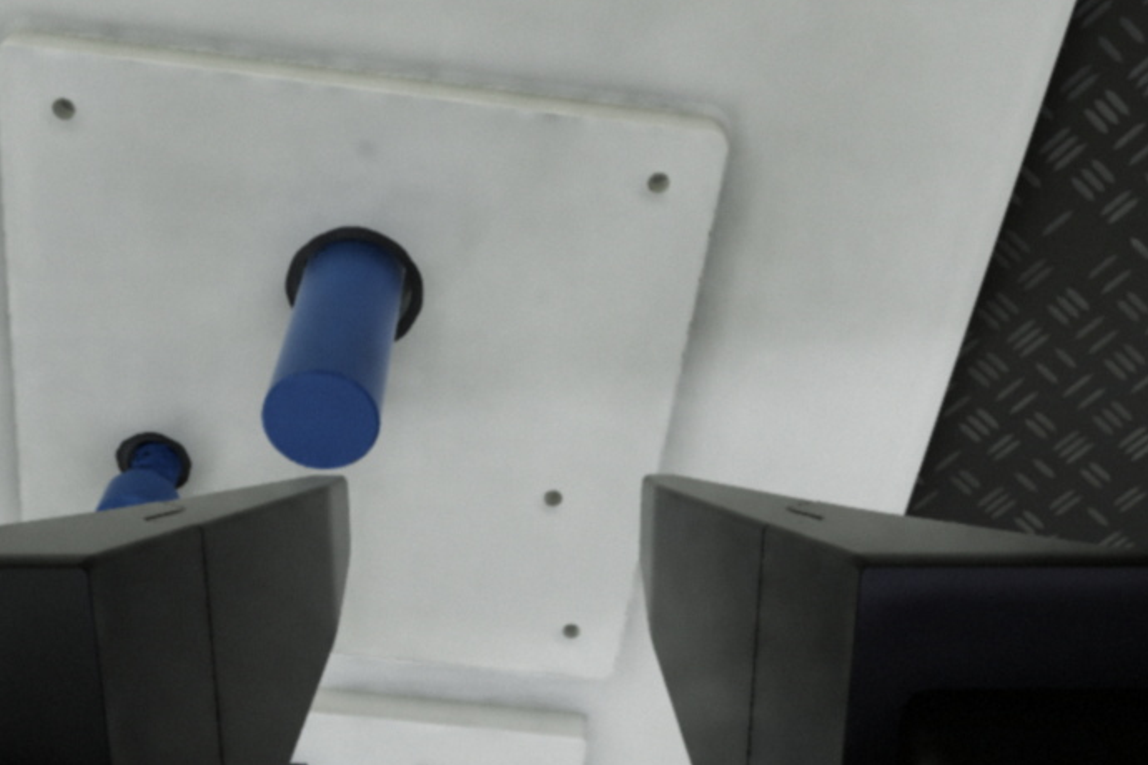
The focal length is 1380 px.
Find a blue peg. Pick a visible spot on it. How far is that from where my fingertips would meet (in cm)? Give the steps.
Where the fingertips would meet: pixel (495, 505), depth ≈ 16.2 cm
Blue peg: pixel (356, 321), depth ≈ 19.6 cm
Ahead = object depth − fingertip depth = 19.6 − 16.2 = 3.4 cm
Right of the fingertips ≈ -2.0 cm
Down from the fingertips ≈ -2.3 cm
Distance = √(ahead² + right² + down²) = √(3.4² + (-2.0)² + (-2.3)²) = 4.6 cm
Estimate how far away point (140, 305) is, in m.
0.222
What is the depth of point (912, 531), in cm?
10.2
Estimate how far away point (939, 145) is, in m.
0.217
